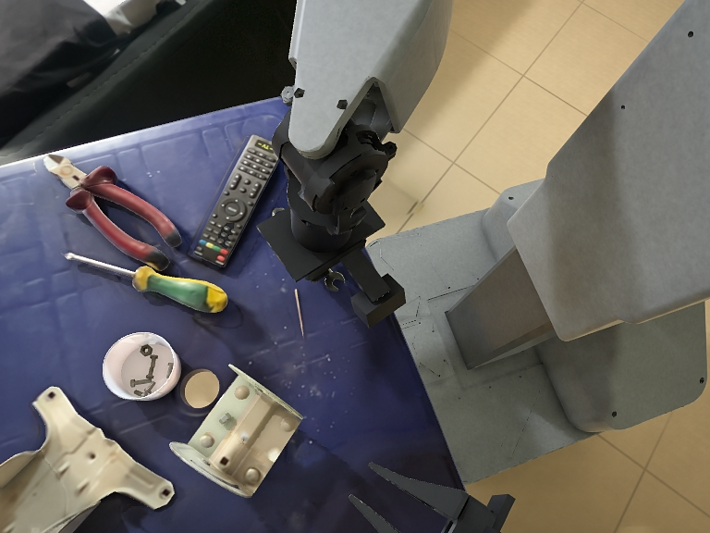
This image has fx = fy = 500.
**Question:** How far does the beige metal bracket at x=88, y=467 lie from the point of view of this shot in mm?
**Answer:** 468 mm

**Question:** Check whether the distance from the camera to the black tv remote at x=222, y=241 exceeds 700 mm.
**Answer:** no

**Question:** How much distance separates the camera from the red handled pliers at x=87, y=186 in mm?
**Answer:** 564 mm

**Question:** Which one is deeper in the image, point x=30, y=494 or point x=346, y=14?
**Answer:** point x=30, y=494

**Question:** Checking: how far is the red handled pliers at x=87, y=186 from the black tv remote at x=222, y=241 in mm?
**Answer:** 167 mm

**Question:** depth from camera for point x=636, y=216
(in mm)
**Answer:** 421 mm

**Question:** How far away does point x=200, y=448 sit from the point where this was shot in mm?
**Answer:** 454 mm

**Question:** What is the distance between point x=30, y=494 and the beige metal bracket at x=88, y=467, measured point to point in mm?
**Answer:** 51 mm

